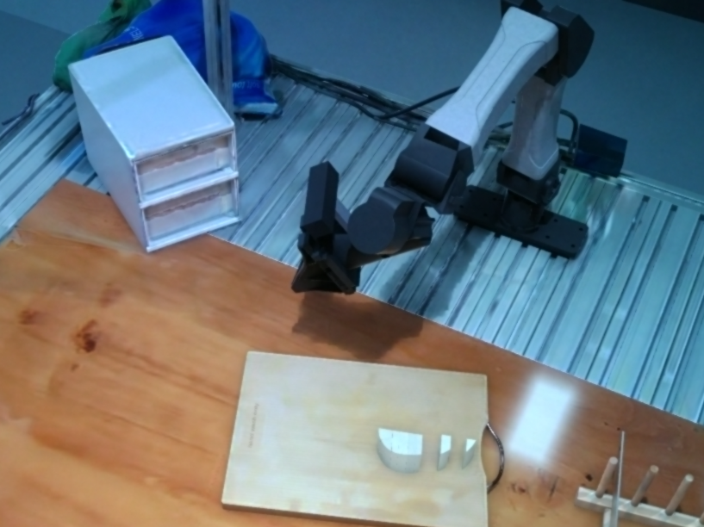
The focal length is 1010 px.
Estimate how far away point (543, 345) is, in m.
1.45
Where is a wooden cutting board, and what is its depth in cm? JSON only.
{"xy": [326, 433], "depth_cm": 131.4}
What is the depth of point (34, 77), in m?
3.00
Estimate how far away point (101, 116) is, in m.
1.44
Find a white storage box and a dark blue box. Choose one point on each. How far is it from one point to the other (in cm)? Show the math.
White storage box: at (138, 133), depth ≈ 141.8 cm
Dark blue box: at (594, 146), depth ≈ 164.1 cm
Gap in the image plane ≈ 71.4 cm
Depth gap = 164.1 - 141.8 = 22.3 cm
Straight-line distance = √(gap in the image plane² + depth gap²) = √(71.4² + 22.3²) = 74.8 cm
